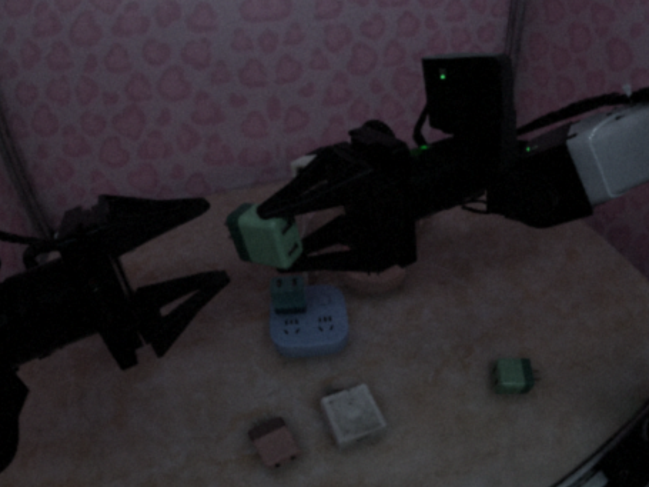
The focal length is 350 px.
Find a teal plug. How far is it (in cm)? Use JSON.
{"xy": [283, 297], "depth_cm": 40.9}
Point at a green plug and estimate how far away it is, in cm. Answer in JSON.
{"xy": [246, 226], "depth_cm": 23.6}
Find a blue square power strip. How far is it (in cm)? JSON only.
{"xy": [331, 336], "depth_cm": 40.5}
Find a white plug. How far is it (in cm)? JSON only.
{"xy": [341, 414], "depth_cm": 32.4}
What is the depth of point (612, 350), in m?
0.390
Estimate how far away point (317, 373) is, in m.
0.397
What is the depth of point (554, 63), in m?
0.675
